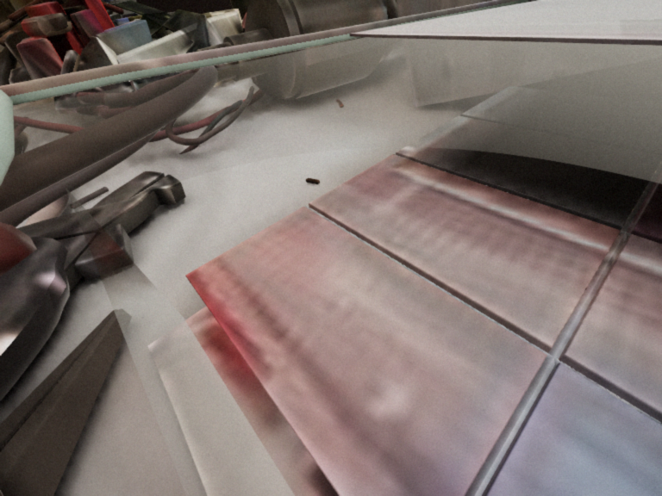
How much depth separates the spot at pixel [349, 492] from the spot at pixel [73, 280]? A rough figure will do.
5 cm

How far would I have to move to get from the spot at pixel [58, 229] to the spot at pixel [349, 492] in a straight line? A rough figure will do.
9 cm

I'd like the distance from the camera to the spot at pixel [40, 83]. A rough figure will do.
3 cm

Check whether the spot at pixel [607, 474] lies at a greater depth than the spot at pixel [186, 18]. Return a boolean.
false

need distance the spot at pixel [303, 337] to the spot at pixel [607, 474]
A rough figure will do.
3 cm

